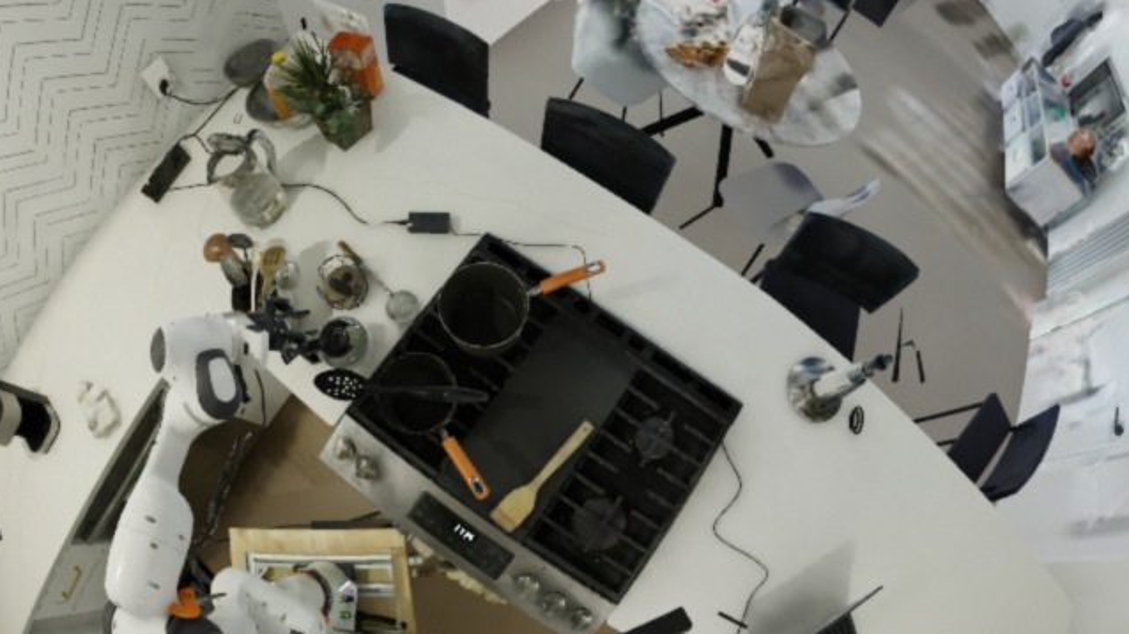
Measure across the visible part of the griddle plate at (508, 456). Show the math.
Physical size ≈ 49.2 cm
Edges: (478, 511), (603, 336)
Size in pixels = √((603 - 478)² + (511 - 336)²) = 215 px
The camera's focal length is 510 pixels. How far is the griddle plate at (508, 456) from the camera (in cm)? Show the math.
Depth = focal length × physical size / size in pixels = 510 × 49.2 / 215 = 116.7 cm
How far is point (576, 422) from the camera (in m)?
1.14
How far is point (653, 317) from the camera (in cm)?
125.9
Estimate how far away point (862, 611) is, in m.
1.05
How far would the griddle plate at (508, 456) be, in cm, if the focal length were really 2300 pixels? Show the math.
Depth = focal length × physical size / size in pixels = 2300 × 49.2 / 215 = 526.3 cm
